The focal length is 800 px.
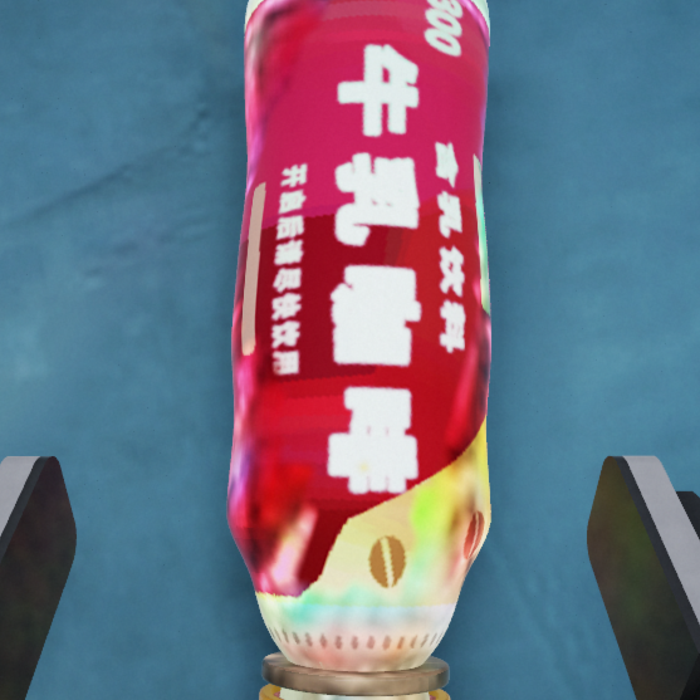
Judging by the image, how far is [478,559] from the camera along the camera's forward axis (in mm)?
186

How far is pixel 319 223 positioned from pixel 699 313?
0.107m

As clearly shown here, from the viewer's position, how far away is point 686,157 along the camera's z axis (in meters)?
0.210

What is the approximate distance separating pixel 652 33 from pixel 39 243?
0.563 feet

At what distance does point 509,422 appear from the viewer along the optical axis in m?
0.194

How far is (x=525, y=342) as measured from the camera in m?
0.198

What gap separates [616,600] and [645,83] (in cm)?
14.9

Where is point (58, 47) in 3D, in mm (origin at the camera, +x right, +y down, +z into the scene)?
(-78, -81, 215)

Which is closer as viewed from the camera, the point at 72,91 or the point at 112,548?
the point at 112,548

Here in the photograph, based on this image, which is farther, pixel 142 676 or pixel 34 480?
pixel 142 676

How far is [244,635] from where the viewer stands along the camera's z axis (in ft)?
0.596

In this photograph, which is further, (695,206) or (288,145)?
(695,206)

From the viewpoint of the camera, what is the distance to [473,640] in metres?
0.182

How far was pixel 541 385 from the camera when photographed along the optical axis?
0.643ft

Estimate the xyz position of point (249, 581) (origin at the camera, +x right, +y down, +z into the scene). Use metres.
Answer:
(-0.023, 0.054, 0.184)

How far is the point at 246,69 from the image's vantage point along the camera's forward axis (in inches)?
6.87

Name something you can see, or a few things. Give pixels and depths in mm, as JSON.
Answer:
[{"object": "red bottle", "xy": [399, 415], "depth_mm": 141}]

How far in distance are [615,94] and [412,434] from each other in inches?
4.92
